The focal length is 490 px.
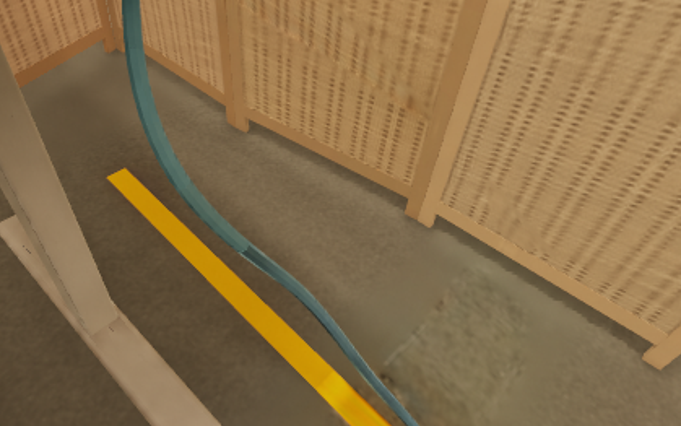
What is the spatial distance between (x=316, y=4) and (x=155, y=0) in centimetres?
50.3

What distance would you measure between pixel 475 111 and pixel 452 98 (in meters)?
0.044

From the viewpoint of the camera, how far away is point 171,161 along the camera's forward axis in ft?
0.802

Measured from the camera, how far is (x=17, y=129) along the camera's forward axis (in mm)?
503

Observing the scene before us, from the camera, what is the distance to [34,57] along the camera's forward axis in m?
1.173

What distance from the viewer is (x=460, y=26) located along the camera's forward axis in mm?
760

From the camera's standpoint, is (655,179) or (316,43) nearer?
(655,179)

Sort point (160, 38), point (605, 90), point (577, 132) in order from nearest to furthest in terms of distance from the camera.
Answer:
1. point (605, 90)
2. point (577, 132)
3. point (160, 38)

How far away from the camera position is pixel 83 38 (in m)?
1.285

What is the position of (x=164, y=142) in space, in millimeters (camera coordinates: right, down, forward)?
(-88, -36, 240)

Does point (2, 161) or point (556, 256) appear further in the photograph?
point (556, 256)

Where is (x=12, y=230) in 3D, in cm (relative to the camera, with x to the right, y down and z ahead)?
(-62.1, 3.0, 90.6)

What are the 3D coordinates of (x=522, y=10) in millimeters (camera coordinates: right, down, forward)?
(252, -285, 696)

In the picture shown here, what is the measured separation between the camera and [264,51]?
1.013 m

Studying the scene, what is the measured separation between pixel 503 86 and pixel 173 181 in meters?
0.652

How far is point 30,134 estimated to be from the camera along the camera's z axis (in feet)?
1.695

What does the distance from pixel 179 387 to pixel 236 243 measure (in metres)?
0.539

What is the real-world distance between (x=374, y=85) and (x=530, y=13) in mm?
304

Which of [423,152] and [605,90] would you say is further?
[423,152]

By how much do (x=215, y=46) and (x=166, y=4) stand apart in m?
0.172

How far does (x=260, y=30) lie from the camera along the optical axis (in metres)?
0.982

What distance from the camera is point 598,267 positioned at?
0.853m

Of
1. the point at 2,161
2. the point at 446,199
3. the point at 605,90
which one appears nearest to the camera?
the point at 2,161
